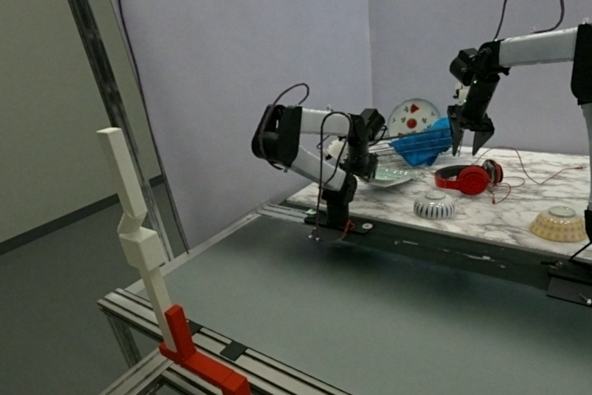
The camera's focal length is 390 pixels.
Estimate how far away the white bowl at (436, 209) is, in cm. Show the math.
Real size ~ 11.1 cm
Edges: (413, 205), (455, 205)
Size in pixels = 455 - 413 = 42 px
Distance = focal length * real size / size in pixels = 390 * 11.1 / 42 = 103.1 cm
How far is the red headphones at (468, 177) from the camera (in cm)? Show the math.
Real size ~ 9.2 cm
Edges: (466, 165), (472, 195)
Size in pixels = sqrt((472 - 466)**2 + (195 - 165)**2) = 31 px
Distance = focal length * real size / size in pixels = 390 * 9.2 / 31 = 115.7 cm
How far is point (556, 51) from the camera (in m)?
0.730
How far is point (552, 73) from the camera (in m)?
1.319
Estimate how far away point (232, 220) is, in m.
1.183
